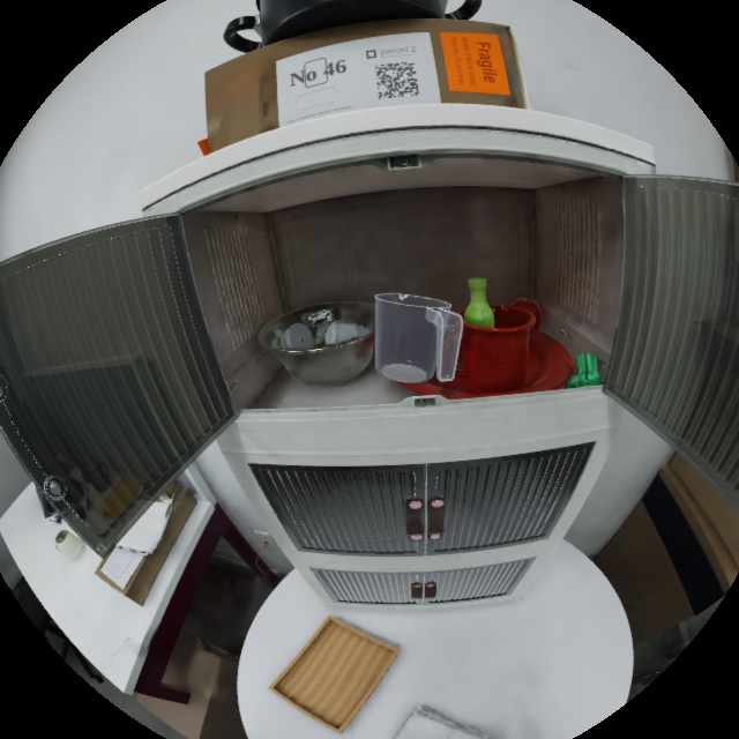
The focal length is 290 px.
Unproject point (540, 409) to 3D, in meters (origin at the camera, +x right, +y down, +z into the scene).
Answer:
(0.156, 0.036, 0.231)

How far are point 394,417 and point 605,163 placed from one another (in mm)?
280

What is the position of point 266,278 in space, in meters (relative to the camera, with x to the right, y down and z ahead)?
(-0.169, -0.148, 0.440)

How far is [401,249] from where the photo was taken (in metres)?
0.446

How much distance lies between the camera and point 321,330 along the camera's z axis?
1.539 ft

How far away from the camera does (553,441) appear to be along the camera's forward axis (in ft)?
0.810

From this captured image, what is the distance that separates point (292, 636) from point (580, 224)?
0.932 metres

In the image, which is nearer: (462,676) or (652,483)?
(462,676)

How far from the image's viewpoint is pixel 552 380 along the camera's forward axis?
26.9 centimetres

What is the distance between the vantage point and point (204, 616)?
95.9cm

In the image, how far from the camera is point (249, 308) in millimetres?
386

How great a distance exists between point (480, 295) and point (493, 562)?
40.9 centimetres

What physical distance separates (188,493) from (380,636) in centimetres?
74.7

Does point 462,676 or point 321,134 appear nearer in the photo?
point 321,134

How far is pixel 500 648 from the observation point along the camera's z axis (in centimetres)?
36.7

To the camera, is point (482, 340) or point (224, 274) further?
point (224, 274)

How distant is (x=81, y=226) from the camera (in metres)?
0.493
